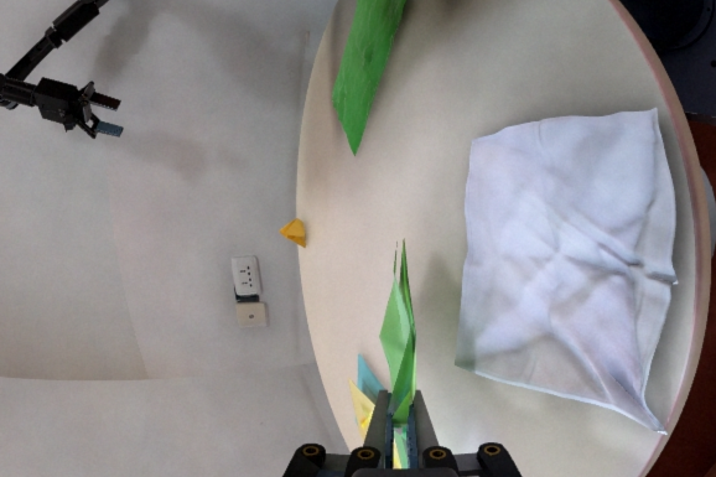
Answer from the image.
What left-right and up-down translation of the end effector aligns it with the green sheet near <358, 53>, leaving depth alone (cm)? Answer: The move is 5.0 centimetres left and 31.8 centimetres up.
please estimate depth for the green sheet near <358, 53>
Use cm. Answer: Estimated at 43.4 centimetres.
